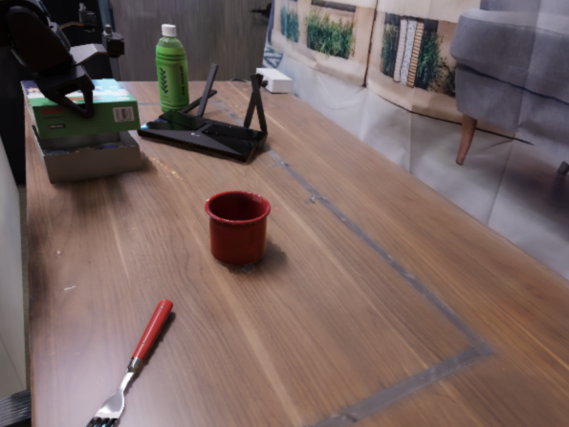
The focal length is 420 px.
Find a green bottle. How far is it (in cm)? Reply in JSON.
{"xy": [179, 94], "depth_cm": 105.2}
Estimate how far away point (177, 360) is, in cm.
46.8
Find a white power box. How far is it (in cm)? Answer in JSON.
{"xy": [273, 76], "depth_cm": 138.1}
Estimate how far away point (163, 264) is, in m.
0.599
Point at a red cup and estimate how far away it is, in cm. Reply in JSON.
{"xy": [233, 236], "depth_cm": 58.6}
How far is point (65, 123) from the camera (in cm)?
69.9
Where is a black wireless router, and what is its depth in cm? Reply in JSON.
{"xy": [225, 141], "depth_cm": 92.6}
